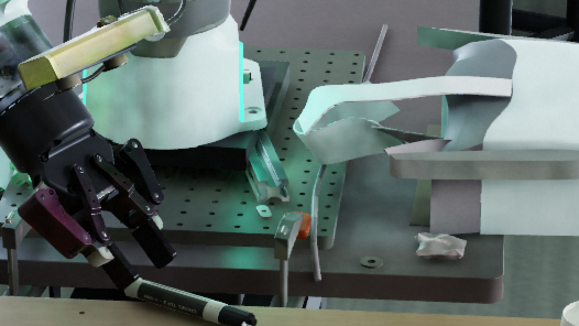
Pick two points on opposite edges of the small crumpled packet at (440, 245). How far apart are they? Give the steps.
Real span ≈ 4.0 cm
Edges: (419, 245), (464, 247)
Apparent span = √((464 - 419)² + (247 - 245)²) = 45 px
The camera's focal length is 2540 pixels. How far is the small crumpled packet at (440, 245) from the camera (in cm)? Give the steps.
Distance from the camera = focal length · real span / apparent span = 2540 · 4.0 / 45 = 225.8 cm
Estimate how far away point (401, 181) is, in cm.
237.4
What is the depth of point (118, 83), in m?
2.31
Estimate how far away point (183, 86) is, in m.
2.29
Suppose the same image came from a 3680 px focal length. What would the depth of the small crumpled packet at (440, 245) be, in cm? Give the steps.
Distance from the camera = focal length · real span / apparent span = 3680 · 4.0 / 45 = 327.1 cm
